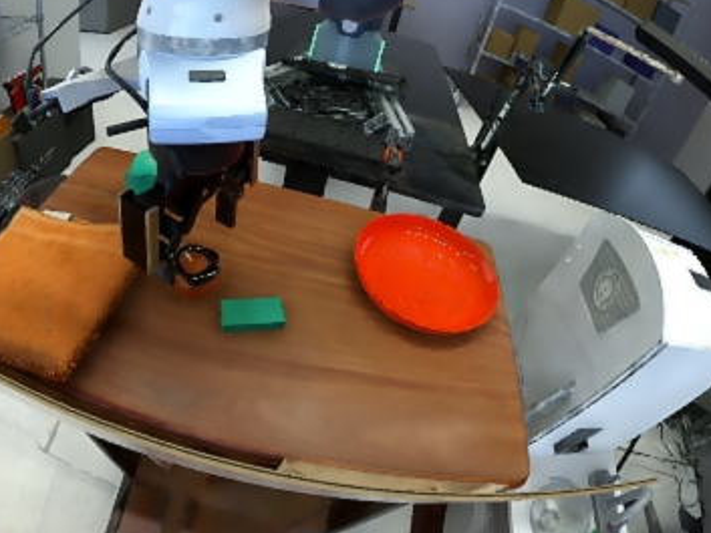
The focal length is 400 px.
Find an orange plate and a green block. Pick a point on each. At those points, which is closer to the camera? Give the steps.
Orange plate: at (442, 294), depth ≈ 45.7 cm
Green block: at (246, 314), depth ≈ 36.6 cm
Comparison: 36.6 < 45.7
Closer: green block
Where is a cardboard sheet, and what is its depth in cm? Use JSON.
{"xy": [200, 459], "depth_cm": 13.6}
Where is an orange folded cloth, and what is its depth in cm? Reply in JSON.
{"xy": [43, 332], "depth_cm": 27.5}
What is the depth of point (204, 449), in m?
0.324
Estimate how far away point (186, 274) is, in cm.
36.4
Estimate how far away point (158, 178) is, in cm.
27.3
